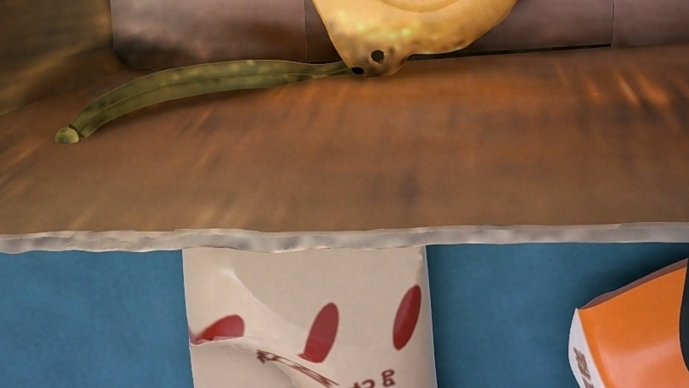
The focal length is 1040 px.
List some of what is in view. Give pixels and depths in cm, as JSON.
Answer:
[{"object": "yellow tape measure", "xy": [370, 31], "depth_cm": 28.4}]

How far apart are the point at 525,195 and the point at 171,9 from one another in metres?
0.166

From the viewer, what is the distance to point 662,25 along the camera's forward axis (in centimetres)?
31.0

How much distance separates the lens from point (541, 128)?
0.233 meters

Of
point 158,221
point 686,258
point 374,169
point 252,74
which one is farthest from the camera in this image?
point 686,258

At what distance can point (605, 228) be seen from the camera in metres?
0.179

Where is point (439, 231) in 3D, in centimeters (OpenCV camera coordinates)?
(1.7, 0.6, 18.2)

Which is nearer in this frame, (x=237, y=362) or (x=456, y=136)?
(x=456, y=136)

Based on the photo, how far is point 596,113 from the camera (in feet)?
0.792

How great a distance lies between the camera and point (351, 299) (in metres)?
0.315

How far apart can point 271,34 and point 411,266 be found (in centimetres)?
8.4

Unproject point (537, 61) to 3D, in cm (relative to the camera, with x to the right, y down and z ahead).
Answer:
(5.5, -3.8, 30.0)

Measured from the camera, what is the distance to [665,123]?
0.231 metres

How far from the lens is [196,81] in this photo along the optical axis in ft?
0.890

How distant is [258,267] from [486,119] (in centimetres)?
9.4

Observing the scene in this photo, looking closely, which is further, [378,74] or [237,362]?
[237,362]

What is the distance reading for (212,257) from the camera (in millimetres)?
306

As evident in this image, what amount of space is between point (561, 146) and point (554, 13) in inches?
4.12
